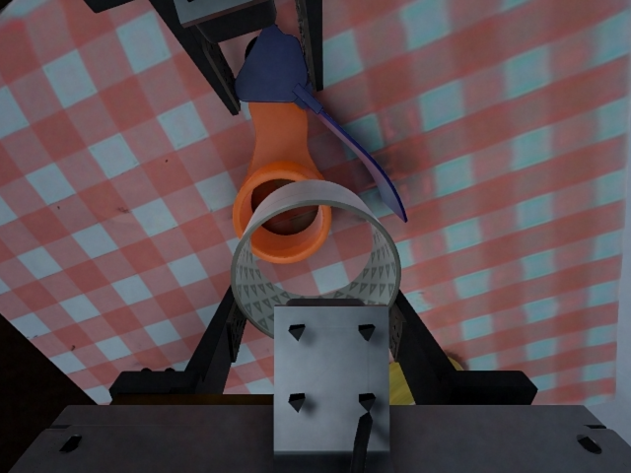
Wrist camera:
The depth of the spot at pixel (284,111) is twenty-one centimetres.
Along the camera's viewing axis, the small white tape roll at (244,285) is fourteen centimetres out.
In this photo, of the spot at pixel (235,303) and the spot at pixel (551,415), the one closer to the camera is the spot at pixel (551,415).
